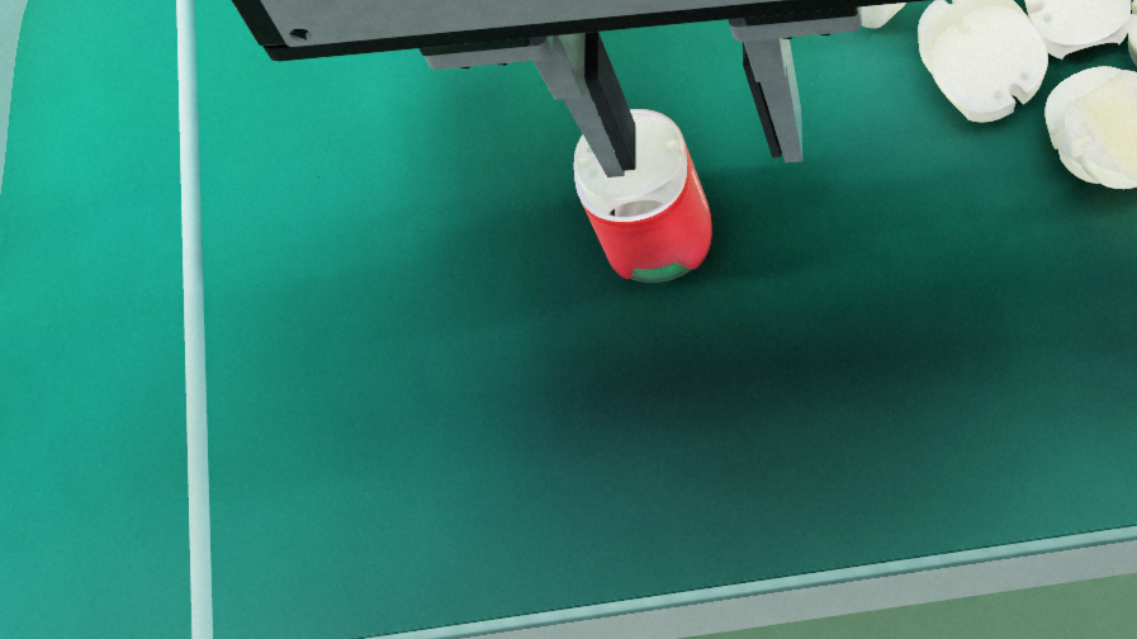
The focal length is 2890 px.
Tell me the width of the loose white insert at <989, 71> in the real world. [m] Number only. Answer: 0.028
